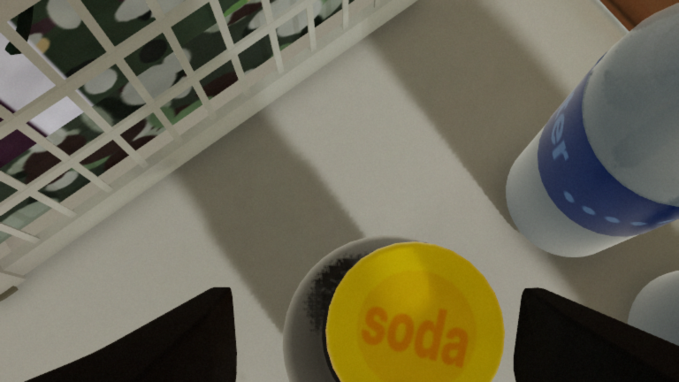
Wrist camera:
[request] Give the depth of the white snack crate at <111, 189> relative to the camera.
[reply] 0.275 m
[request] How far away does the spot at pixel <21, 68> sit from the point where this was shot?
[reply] 0.191 m
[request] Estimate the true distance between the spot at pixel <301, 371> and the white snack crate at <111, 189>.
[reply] 0.160 m
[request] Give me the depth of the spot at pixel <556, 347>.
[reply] 0.080 m
